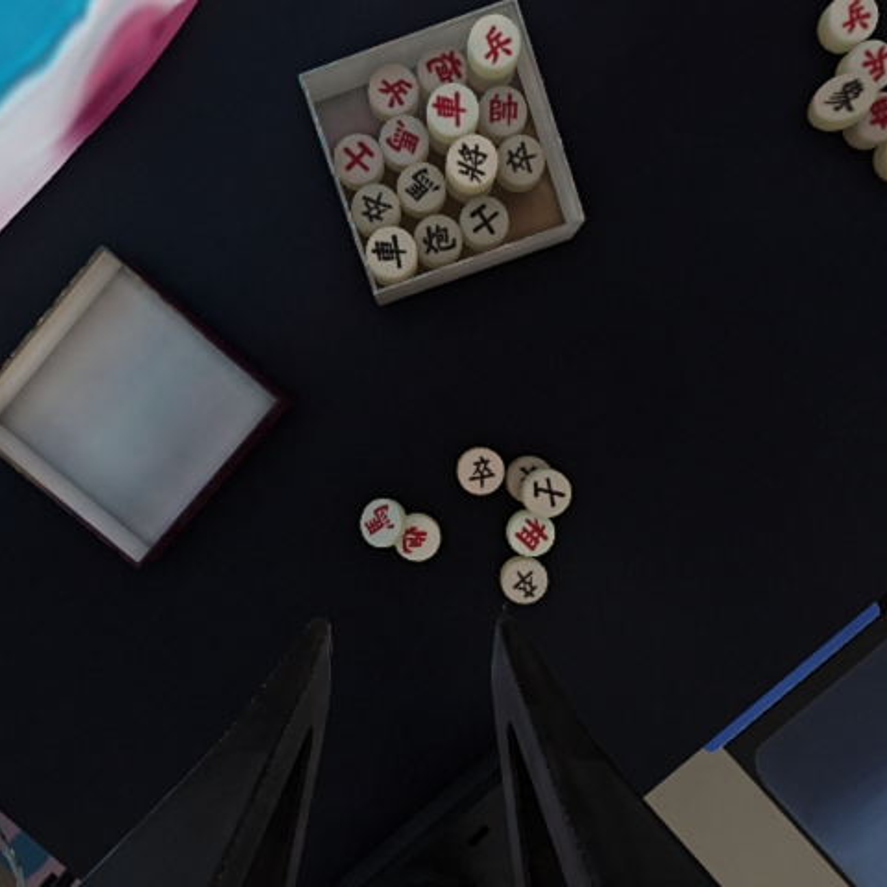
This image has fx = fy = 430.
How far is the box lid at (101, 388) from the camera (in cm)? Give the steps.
Actual span ~ 12.9 cm
Endpoints: (31, 330), (219, 487)
Span in the image = sqrt((219 - 31)**2 + (487 - 330)**2) = 245 px
Depth = focal length * actual span / span in the image = 430 * 12.9 / 245 = 22.6 cm
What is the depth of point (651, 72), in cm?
23.9
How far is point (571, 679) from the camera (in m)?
0.260
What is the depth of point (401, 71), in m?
0.224
